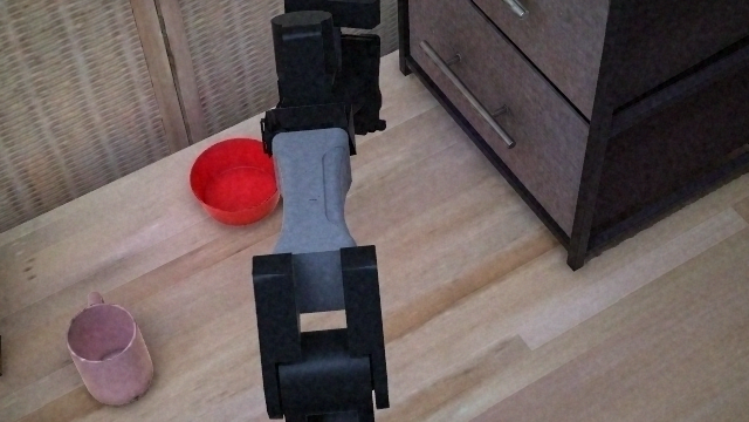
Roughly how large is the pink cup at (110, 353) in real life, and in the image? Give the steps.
Actual span ≈ 11.8 cm
Opposite edges: (87, 307), (133, 399)
Apparent span = sqrt((133 - 87)^2 + (399 - 307)^2) = 103 px
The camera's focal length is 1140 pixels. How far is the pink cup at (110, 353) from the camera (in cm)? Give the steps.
Distance = focal length * actual span / apparent span = 1140 * 11.8 / 103 = 130.6 cm
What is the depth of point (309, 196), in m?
0.90
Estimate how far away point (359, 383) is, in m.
0.83
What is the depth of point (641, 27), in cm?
110.1
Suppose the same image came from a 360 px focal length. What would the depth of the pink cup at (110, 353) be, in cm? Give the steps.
Distance = focal length * actual span / apparent span = 360 * 11.8 / 103 = 41.2 cm
